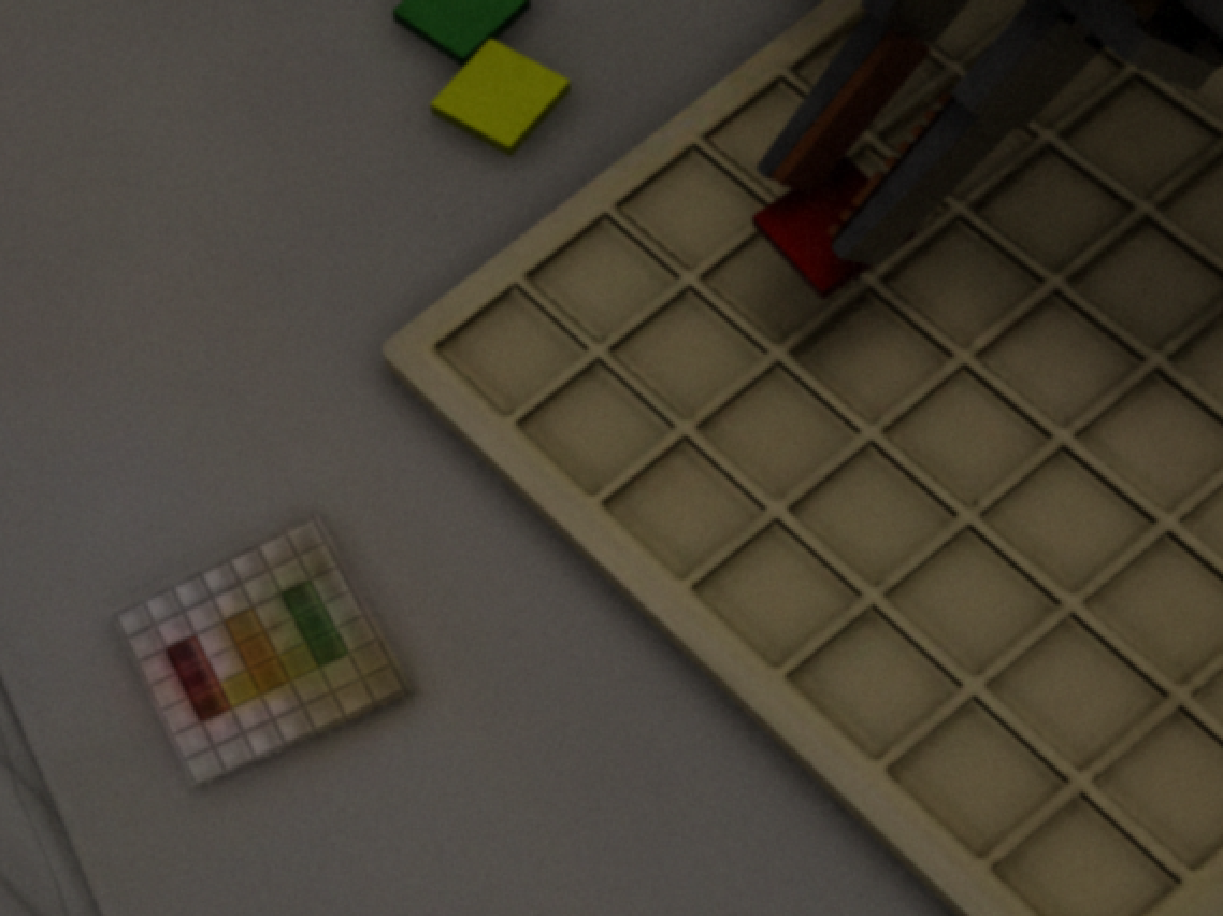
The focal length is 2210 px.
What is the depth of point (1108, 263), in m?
0.500
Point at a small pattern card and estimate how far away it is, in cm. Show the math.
Pixel: (254, 676)
Opposite edges: (155, 705), (366, 602)
Size in the image = √((366 − 155)² + (705 − 602)²) = 235 px
True size ≈ 5.3 cm
Distance from the camera = focal length × true size ÷ size in the image = 2210 × 5.3 ÷ 235 = 49.8 cm
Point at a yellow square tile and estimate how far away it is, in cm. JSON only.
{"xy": [495, 115], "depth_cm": 54.5}
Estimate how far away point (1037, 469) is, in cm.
48.1
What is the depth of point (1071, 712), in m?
0.457
